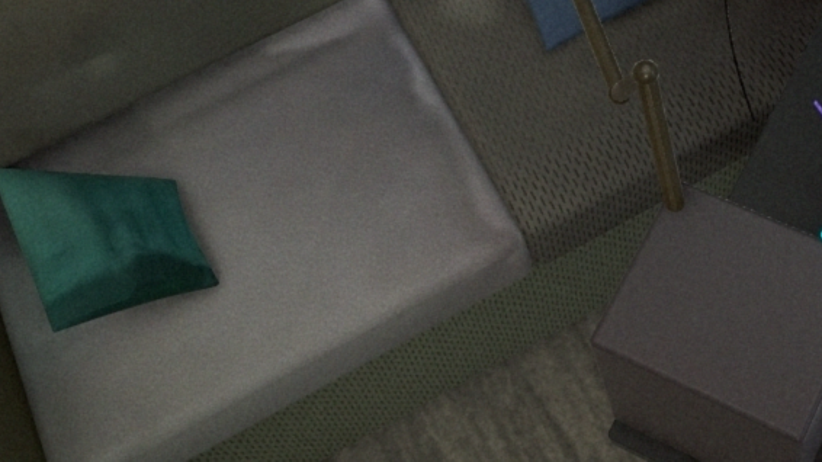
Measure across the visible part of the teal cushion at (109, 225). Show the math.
Physical size ≈ 23.6 cm
Edges: (22, 251), (181, 205)
Size in the image = √((181 - 22)² + (251 - 205)²) = 166 px
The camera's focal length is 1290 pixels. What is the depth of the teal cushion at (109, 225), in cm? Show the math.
Depth = focal length × physical size / size in the image = 1290 × 23.6 / 166 = 183.4 cm
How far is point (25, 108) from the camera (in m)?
1.91
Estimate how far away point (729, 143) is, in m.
1.94
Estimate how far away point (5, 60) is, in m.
1.84
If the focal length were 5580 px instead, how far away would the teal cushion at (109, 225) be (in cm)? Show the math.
Depth = focal length × physical size / size in the image = 5580 × 23.6 / 166 = 793.3 cm
